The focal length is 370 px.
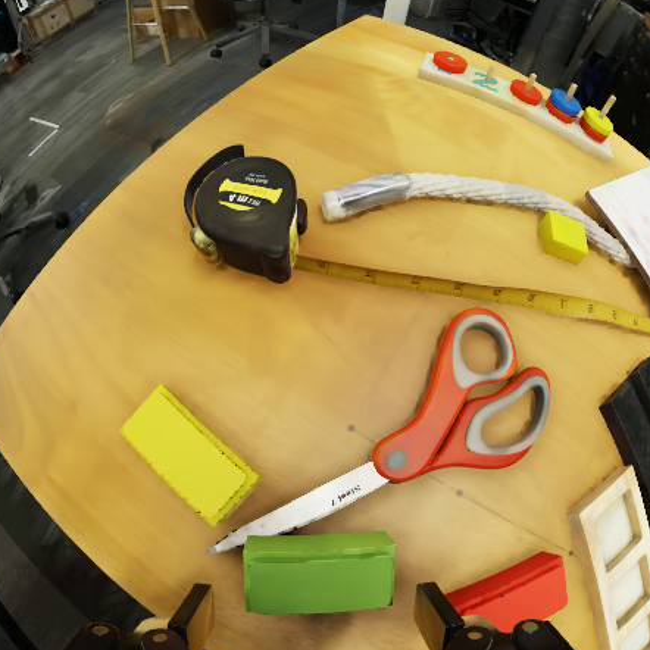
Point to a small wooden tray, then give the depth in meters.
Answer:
[619,538], 0.145 meters

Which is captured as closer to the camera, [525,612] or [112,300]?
[525,612]

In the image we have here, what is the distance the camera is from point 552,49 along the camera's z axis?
33.60 inches

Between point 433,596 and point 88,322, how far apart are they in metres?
0.226

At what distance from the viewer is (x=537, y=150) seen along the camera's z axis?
0.265 metres

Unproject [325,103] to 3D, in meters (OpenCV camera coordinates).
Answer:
(0.002, -0.186, 0.269)

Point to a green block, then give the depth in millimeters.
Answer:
[362,569], 123 millimeters

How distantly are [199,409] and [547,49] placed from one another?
1502mm

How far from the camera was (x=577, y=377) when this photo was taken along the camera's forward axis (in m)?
0.188

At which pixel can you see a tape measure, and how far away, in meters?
(247, 216), 0.179 meters

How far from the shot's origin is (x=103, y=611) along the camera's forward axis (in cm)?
73.7

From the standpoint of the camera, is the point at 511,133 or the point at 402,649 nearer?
the point at 402,649

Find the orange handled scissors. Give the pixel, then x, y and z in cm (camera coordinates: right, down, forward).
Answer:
(400, 452), at (3.5, 5.8, 15.8)

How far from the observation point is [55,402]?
6.65 inches

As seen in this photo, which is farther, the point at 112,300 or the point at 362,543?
the point at 112,300

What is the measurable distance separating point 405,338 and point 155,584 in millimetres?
186

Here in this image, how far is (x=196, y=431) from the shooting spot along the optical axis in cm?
14.6

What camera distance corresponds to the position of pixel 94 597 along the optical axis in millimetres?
750

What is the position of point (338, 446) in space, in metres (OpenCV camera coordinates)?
(0.007, 0.059, 0.170)

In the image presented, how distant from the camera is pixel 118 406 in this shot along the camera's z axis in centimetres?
17.1

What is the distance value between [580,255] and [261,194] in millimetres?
214

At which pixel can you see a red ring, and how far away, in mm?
(440,61), 277 mm

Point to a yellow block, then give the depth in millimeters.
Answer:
(175, 447), 143 millimeters
